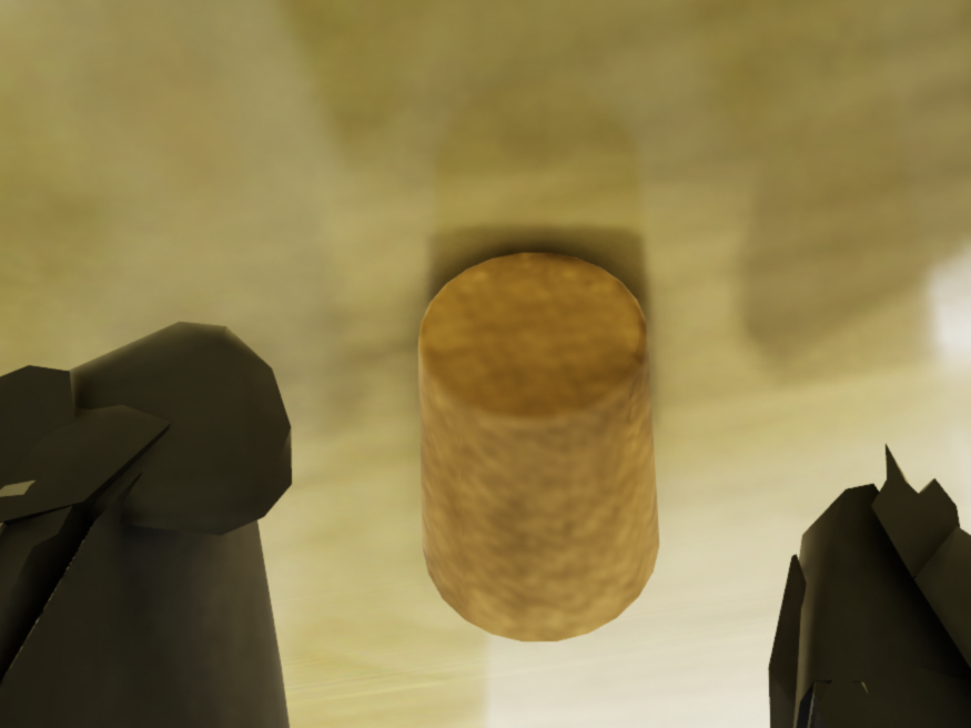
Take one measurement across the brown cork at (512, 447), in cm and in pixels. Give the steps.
True size ≈ 1.9 cm
Edges: (420, 449), (653, 444)
Size in the image = √((653 − 420)² + (449 − 444)²) = 233 px
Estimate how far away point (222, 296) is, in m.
0.109
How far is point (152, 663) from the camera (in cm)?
6.2
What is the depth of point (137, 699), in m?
0.061
